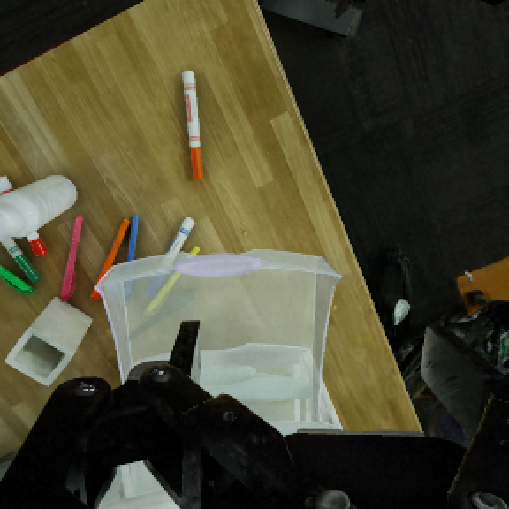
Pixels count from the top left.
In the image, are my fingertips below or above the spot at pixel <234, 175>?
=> Below
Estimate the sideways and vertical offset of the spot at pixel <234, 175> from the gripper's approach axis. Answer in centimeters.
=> Left 4 centimeters, then up 3 centimeters
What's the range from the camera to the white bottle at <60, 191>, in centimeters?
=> 51 centimeters
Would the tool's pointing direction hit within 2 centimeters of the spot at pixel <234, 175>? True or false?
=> False
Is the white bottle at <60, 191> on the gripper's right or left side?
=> Left
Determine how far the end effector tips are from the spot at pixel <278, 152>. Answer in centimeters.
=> 43 centimeters
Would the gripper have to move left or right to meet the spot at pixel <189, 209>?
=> Left
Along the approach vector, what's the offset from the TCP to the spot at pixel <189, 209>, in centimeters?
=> 43 centimeters
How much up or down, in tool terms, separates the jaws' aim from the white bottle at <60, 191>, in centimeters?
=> Up 2 centimeters
